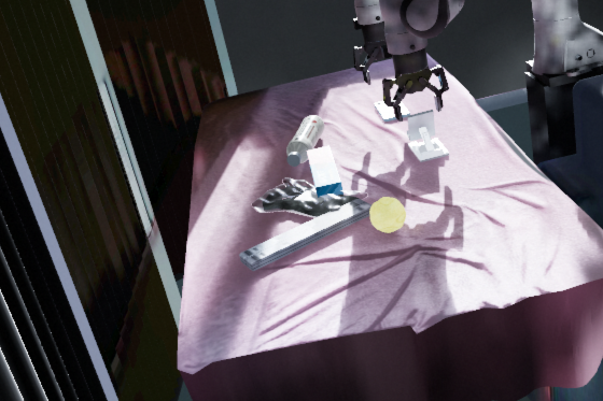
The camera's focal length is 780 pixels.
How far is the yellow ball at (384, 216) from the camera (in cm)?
147.3
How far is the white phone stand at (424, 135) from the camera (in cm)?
181.5
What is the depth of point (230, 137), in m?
2.209
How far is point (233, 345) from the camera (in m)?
1.287
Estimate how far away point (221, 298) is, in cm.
143.0
